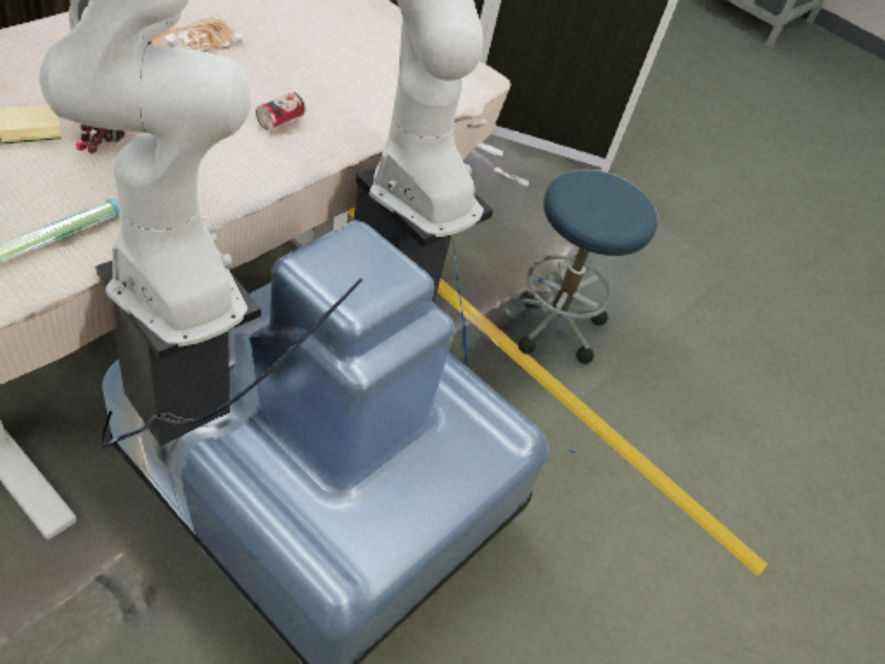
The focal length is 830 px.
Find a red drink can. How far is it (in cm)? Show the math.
Location: (286, 111)
Opposite edges: (257, 120), (304, 102)
Size in the image = sqrt((304 - 257)^2 + (120 - 102)^2) = 50 px
Actual size: about 9.7 cm
Depth = focal length * actual size / size in the image = 830 * 9.7 / 50 = 161.0 cm
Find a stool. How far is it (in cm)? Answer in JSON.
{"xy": [578, 197], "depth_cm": 209.6}
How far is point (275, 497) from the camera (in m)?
1.49
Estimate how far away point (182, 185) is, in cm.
114.3
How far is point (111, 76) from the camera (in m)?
1.01
